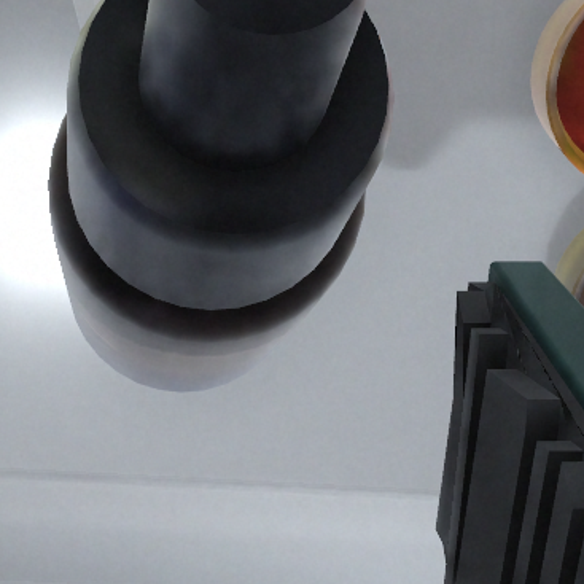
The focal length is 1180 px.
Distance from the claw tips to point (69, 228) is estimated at 0.019 metres.
